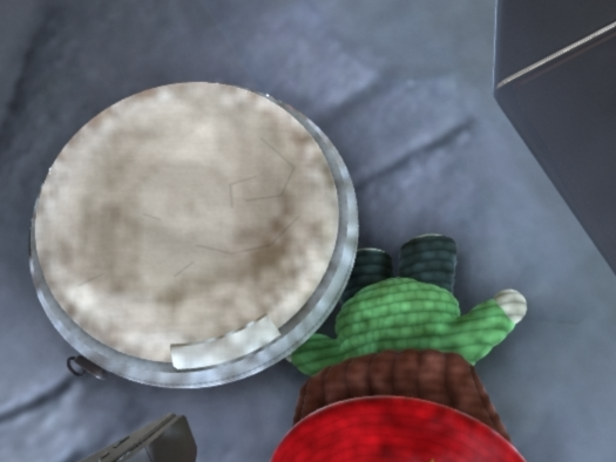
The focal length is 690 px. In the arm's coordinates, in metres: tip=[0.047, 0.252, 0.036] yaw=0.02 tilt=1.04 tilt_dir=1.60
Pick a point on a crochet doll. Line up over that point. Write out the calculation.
Crochet doll: at (412, 457)
Where the gripper would land: (421, 425)
Error right in the image ≈ -0.002 m
Error up in the image ≈ -0.008 m
Image right, in the arm's axes = (cos(yaw), sin(yaw)) = (cos(0.02), sin(0.02)) = (1.000, 0.020)
Image up, in the arm's axes = (-sin(yaw), cos(yaw)) = (-0.020, 1.000)
Move = error right * image right + error up * image up = -0.002 * (1.000, 0.020) + (-0.008) * (-0.020, 1.000) = (-0.002, -0.008) m
Goal = tip + move = (0.047, 0.252) + (-0.002, -0.008) = (0.045, 0.244) m
Length of the move = sqrt((-0.002)^2 + (-0.008)^2) = 0.008 m
Lined up before the move (within 0.02 m)? 0.008 < 0.02, so yes
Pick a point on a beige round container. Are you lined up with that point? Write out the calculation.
Beige round container: at (144, 197)
Where the gripper would land: (421, 425)
Error right in the image ≈ -0.081 m
Error up in the image ≈ 0.067 m
Image right, in the arm's axes = (cos(yaw), sin(yaw)) = (cos(0.02), sin(0.02)) = (1.000, 0.020)
Image up, in the arm's axes = (-sin(yaw), cos(yaw)) = (-0.020, 1.000)
Move = error right * image right + error up * image up = -0.081 * (1.000, 0.020) + 0.067 * (-0.020, 1.000) = (-0.082, 0.065) m
Goal = tip + move = (0.047, 0.252) + (-0.082, 0.065) = (-0.035, 0.317) m
Length of the move = sqrt((-0.082)^2 + 0.065^2) = 0.105 m
Lined up (within 0.02 m)? 0.105 >= 0.02, so no
